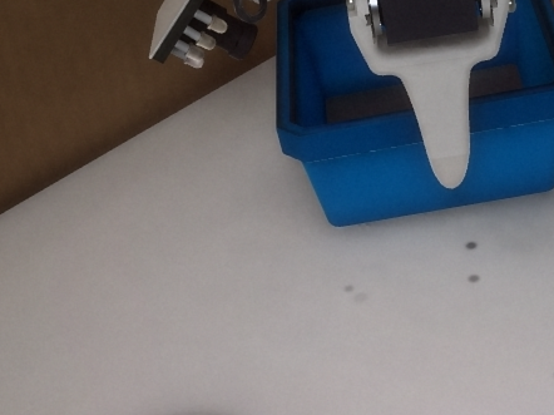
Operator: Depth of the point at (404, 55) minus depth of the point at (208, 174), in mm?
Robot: -144 mm
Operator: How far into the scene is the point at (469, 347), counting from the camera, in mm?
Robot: 390 mm
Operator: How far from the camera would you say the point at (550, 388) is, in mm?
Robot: 369 mm
